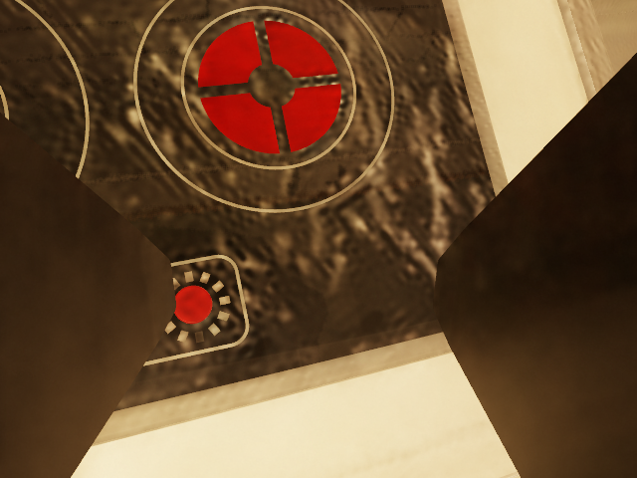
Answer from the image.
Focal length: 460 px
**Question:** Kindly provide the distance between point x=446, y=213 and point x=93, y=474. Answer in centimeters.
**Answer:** approx. 14.0 cm

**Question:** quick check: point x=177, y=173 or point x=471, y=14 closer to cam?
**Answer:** point x=177, y=173

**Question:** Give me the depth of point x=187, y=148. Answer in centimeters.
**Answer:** approx. 15.1 cm

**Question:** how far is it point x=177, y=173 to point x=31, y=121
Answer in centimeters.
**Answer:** approx. 4.7 cm

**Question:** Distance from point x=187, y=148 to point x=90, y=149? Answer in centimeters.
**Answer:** approx. 3.0 cm

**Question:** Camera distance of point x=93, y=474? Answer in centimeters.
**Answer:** approx. 13.3 cm

